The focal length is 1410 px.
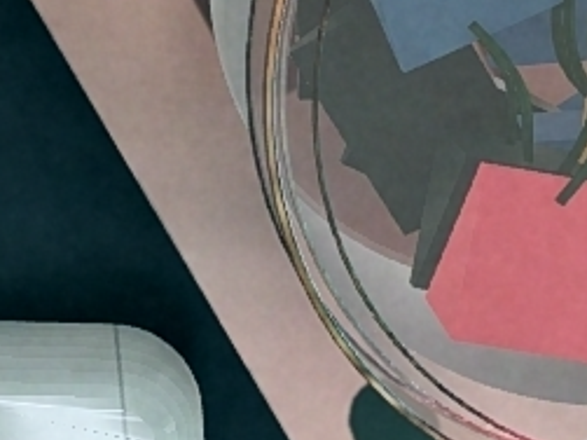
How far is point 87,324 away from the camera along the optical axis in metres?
0.23

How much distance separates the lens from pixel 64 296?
233 millimetres

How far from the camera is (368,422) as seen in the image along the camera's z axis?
0.733 feet

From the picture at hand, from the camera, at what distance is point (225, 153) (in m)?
0.20

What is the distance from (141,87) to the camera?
19.9 centimetres

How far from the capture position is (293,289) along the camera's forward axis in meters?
0.21

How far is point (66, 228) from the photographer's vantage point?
0.751 feet
